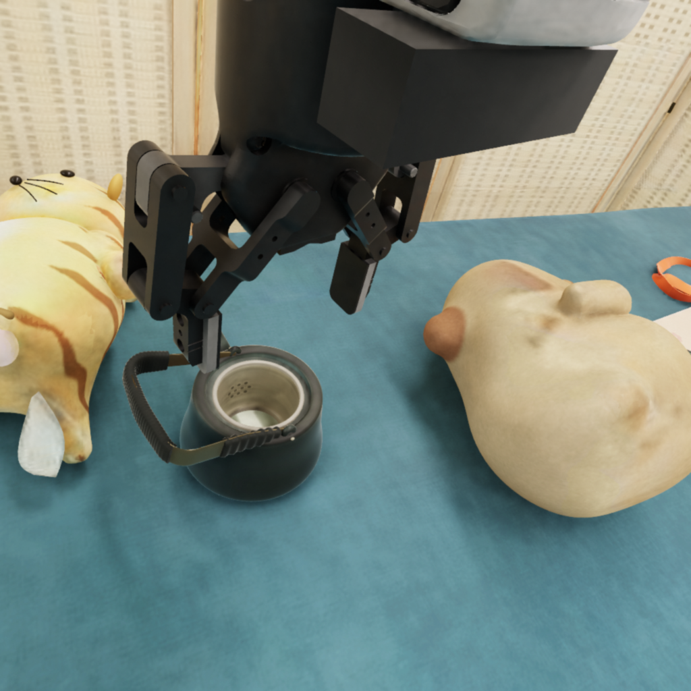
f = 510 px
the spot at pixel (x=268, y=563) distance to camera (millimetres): 299
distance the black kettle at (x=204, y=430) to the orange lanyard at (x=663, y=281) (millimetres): 610
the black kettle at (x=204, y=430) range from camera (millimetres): 294
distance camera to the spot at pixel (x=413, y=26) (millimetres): 113
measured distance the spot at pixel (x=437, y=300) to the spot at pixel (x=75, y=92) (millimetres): 546
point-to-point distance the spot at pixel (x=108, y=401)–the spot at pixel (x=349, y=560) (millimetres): 197
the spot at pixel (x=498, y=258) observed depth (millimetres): 612
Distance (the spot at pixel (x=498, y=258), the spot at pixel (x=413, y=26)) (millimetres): 528
